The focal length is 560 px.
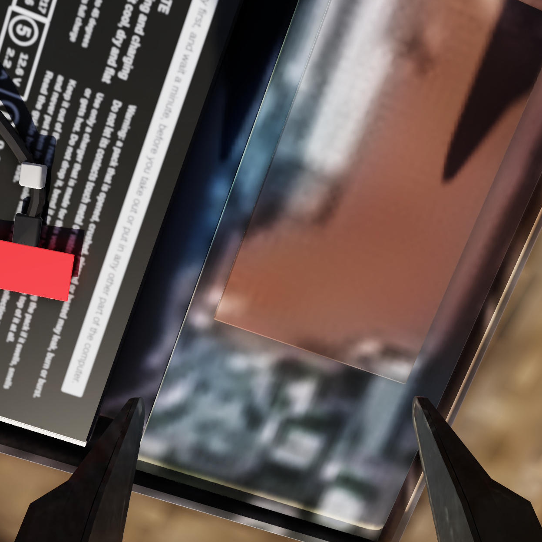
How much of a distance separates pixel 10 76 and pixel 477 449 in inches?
7.52

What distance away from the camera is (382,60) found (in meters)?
0.154

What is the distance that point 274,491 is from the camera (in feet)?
0.586

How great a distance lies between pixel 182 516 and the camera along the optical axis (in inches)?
7.70

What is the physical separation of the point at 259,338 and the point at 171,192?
5.1cm

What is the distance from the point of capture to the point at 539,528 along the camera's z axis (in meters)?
0.095

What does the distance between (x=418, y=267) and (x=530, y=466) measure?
3.72 inches

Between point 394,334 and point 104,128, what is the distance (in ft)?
0.338

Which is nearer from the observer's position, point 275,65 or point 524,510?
point 524,510

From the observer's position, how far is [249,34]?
0.158 metres

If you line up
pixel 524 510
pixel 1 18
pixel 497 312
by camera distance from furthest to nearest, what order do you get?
pixel 497 312 → pixel 1 18 → pixel 524 510

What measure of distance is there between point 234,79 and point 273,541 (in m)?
0.158

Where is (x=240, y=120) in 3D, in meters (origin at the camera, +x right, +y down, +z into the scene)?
(-0.009, -0.044, 0.162)

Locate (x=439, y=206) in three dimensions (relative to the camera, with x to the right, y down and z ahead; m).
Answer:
(0.049, -0.019, 0.162)

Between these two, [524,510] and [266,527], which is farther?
[266,527]

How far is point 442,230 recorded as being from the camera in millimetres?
164

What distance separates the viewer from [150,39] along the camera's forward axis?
0.149 metres

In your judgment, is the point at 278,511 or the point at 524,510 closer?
the point at 524,510

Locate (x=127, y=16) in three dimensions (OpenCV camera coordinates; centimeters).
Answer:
(-3.8, -6.8, 14.8)

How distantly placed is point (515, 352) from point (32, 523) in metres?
0.160

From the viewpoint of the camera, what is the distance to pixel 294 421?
175mm

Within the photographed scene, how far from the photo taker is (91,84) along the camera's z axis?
0.150 m

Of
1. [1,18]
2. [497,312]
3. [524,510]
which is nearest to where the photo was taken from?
[524,510]
